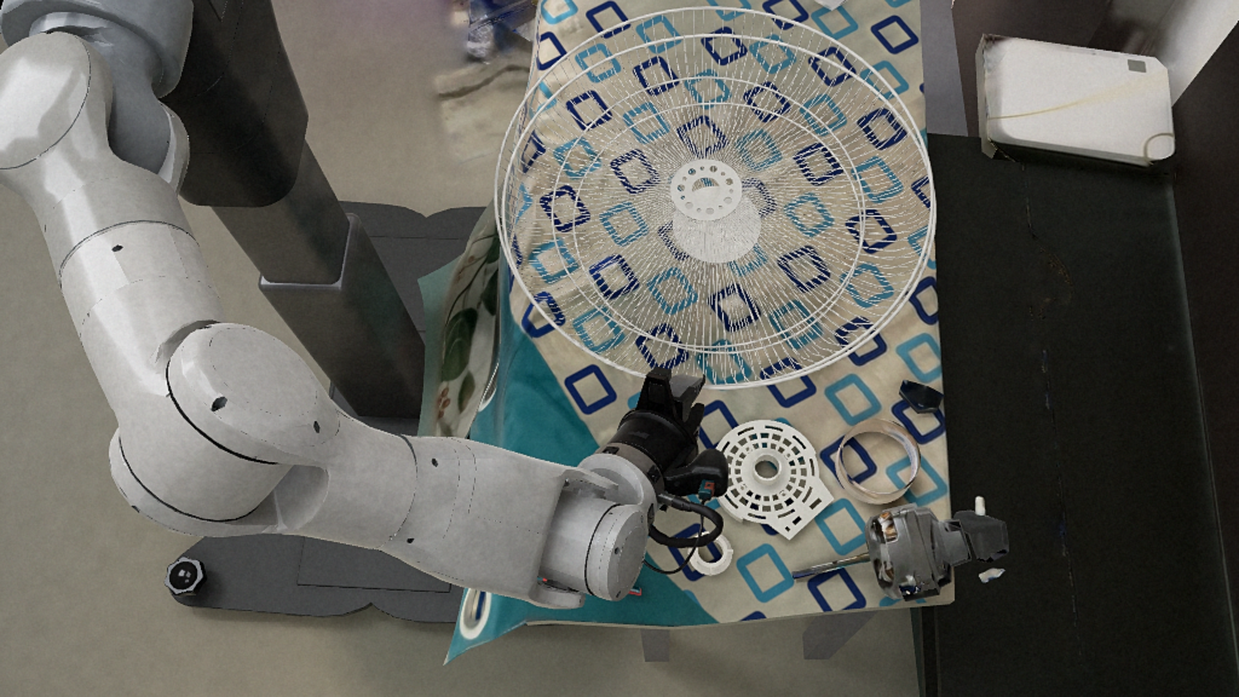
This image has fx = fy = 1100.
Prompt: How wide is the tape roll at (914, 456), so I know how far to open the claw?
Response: approximately 8.7 cm

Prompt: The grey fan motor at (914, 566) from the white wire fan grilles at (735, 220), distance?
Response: approximately 42.3 cm

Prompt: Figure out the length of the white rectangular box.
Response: approximately 23.7 cm

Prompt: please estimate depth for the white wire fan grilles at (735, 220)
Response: approximately 121.6 cm

